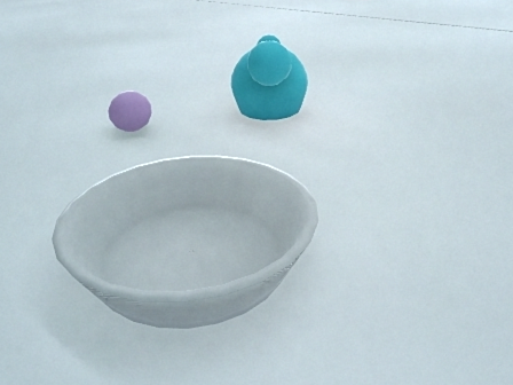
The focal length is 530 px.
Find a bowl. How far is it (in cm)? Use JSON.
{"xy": [200, 211], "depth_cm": 23.6}
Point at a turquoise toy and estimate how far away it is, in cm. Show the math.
Pixel: (277, 94)
Edge pixels: (241, 57), (296, 113)
Span in pixels = √((296 - 241)² + (113 - 57)²) = 78 px
Real span ≈ 5.1 cm
Depth = focal length × real span / span in pixels = 530 × 5.1 / 78 = 34.7 cm
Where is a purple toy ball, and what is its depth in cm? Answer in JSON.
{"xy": [131, 118], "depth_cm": 32.5}
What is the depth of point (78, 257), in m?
0.188
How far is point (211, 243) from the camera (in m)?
0.213
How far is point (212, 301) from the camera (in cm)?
16.2
